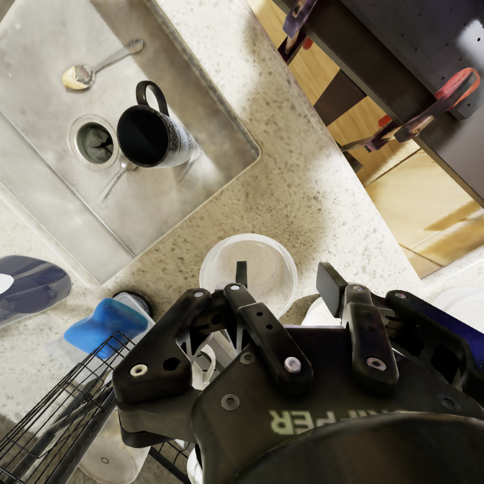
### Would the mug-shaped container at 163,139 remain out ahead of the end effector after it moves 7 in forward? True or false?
true

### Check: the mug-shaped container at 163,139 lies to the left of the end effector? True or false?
true

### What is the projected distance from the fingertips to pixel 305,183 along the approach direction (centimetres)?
20.2 cm

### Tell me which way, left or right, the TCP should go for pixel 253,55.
left

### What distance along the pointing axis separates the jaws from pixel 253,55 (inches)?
8.4 in

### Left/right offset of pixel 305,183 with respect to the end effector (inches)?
right by 2.7 in

